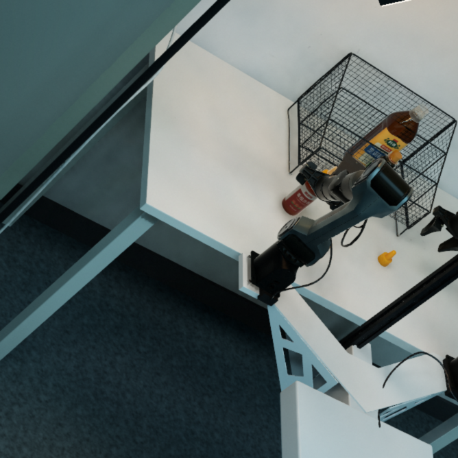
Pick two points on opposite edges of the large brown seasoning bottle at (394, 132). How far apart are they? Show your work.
Actual span ≈ 15.1 cm
Endpoints: (377, 147), (426, 106)
Span in the image = √((426 − 377)² + (147 − 106)²) = 64 px
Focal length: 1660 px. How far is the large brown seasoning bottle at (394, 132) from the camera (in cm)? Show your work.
Depth = focal length × actual span / span in the image = 1660 × 15.1 / 64 = 391.7 cm
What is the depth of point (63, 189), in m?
4.355
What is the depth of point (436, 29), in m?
3.959
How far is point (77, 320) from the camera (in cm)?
432.4
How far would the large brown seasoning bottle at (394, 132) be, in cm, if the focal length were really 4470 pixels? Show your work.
Depth = focal length × actual span / span in the image = 4470 × 15.1 / 64 = 1054.6 cm
